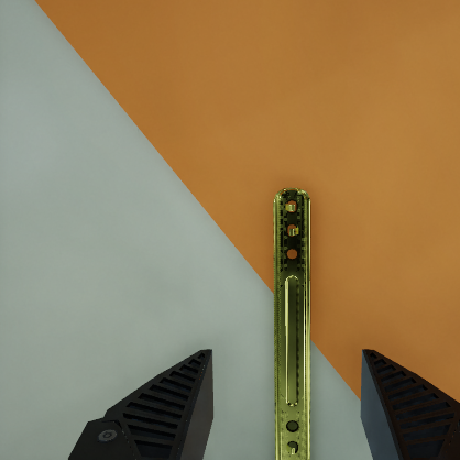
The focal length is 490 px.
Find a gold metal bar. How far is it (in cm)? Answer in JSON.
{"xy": [296, 300], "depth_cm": 21.5}
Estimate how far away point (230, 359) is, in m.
0.222
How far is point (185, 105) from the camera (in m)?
0.208
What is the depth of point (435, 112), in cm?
20.7
